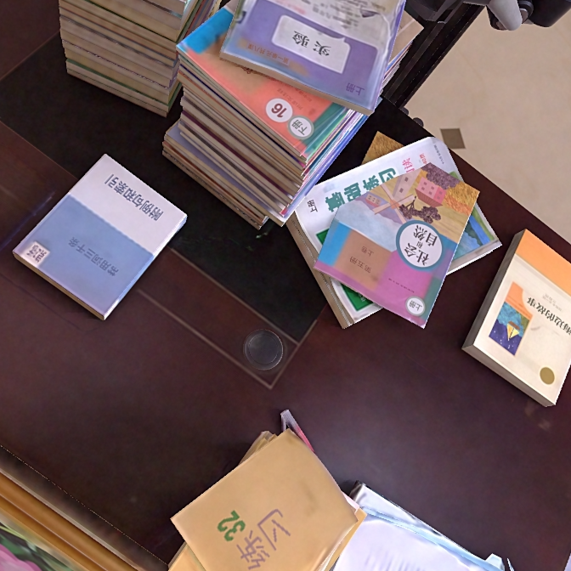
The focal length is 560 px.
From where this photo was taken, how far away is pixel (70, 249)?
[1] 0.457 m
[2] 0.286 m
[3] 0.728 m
3
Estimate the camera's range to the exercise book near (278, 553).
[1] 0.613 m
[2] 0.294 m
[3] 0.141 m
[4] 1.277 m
1
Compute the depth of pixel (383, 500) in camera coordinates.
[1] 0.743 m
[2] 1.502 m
1
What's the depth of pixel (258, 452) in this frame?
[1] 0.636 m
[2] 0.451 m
1
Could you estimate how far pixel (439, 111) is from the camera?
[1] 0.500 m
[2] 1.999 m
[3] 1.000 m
2
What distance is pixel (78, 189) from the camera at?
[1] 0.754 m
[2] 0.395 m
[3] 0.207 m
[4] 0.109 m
1
